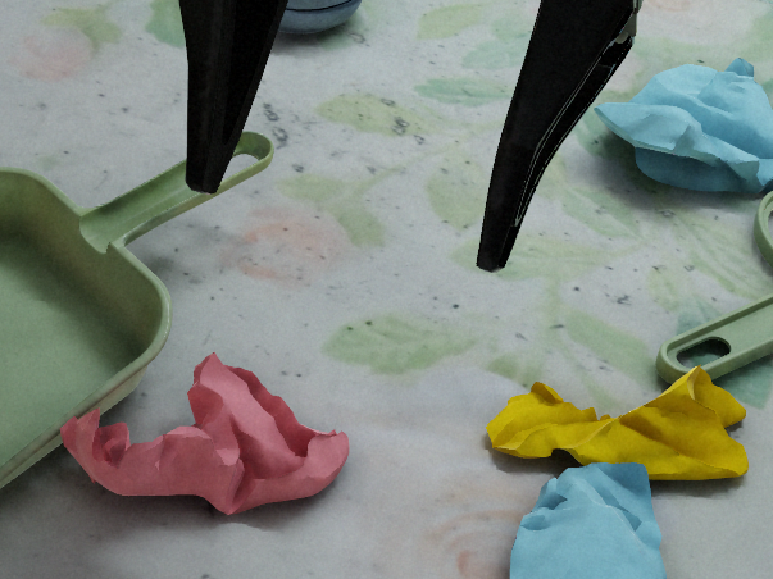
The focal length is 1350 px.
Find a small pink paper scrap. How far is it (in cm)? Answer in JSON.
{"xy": [262, 451], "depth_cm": 41.1}
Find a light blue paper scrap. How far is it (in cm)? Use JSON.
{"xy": [608, 555], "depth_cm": 38.3}
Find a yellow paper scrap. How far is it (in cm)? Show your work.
Pixel: (680, 422)
Edges: (491, 440), (742, 419)
Size in the image = sqrt((742 - 491)**2 + (440 - 419)**2) = 252 px
Real size ~ 8.6 cm
Distance = focal length * real size / size in the image = 1350 * 8.6 / 252 = 46.1 cm
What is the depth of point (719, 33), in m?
0.647
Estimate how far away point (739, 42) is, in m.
0.641
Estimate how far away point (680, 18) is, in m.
0.656
